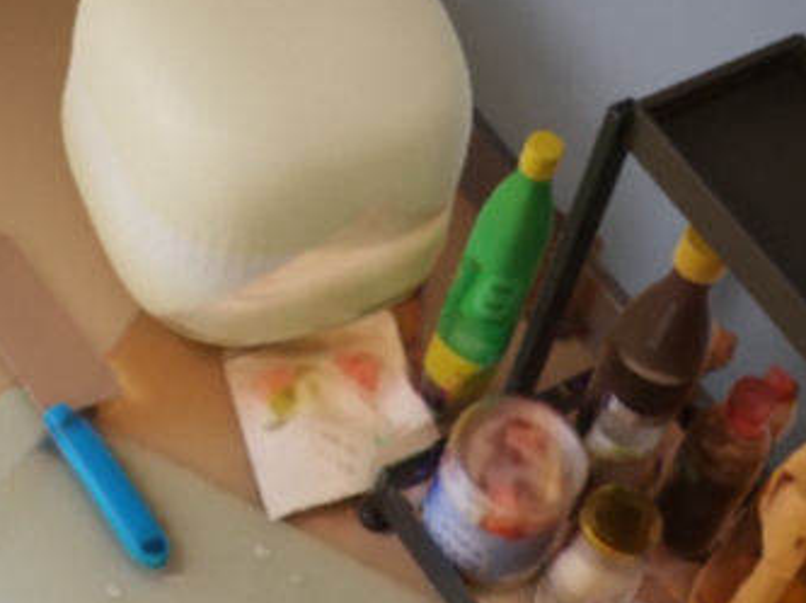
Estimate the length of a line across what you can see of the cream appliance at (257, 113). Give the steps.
True size ~ 28.2 cm
Edges: (67, 161), (464, 62)
Apparent size = sqrt((464 - 67)**2 + (161 - 62)**2) = 409 px
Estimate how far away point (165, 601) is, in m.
1.41
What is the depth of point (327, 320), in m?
1.49
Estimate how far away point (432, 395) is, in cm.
149.6
